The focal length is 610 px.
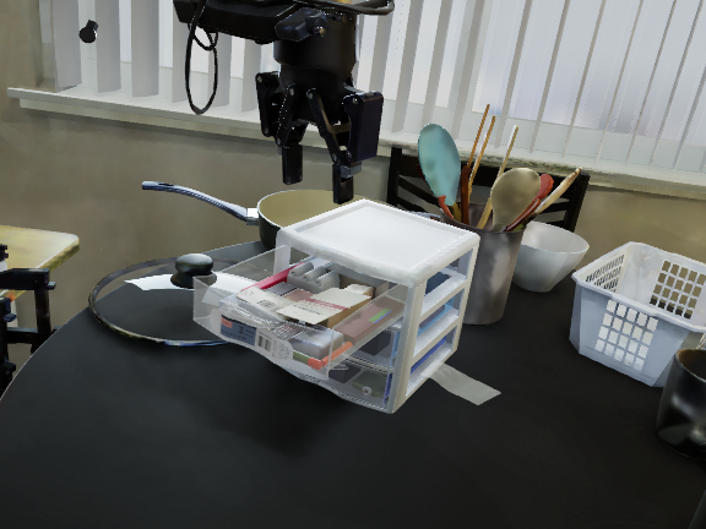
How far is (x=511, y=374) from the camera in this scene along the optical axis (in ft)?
2.613

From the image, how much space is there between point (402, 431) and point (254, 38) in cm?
42.3

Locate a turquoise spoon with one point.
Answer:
(436,154)

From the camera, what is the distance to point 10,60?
139.7 cm

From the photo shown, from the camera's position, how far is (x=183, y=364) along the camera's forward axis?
0.735m

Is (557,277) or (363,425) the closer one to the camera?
(363,425)

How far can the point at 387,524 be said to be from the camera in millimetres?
541

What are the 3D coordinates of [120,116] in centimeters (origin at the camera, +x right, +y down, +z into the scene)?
(-51.4, -32.8, 140.1)

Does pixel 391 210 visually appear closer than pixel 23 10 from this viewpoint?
Yes

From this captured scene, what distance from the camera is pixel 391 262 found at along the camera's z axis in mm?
660

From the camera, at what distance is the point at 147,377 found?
70.3cm

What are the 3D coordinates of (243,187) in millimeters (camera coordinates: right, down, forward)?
(-265, -186, 1513)

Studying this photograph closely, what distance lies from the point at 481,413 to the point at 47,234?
82.6 centimetres

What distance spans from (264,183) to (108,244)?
0.424 meters

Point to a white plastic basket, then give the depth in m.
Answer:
(622,343), 0.905 m

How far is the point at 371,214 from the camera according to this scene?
2.635 ft

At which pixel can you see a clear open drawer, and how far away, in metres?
(278, 336), 0.546 metres

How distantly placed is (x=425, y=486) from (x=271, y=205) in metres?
0.680

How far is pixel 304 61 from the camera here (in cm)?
51.1

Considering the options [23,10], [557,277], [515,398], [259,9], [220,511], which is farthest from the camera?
[23,10]

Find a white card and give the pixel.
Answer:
(320, 303)
